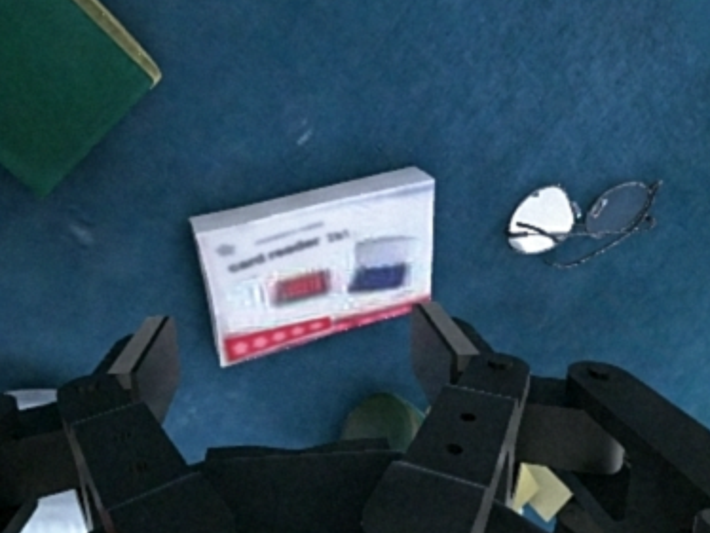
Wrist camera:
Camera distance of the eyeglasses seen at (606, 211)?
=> 37.9 cm
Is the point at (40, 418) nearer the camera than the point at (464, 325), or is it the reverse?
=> the point at (40, 418)
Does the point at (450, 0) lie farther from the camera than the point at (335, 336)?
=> no
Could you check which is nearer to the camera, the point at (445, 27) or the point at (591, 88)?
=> the point at (445, 27)
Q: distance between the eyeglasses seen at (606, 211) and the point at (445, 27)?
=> 18.7 cm
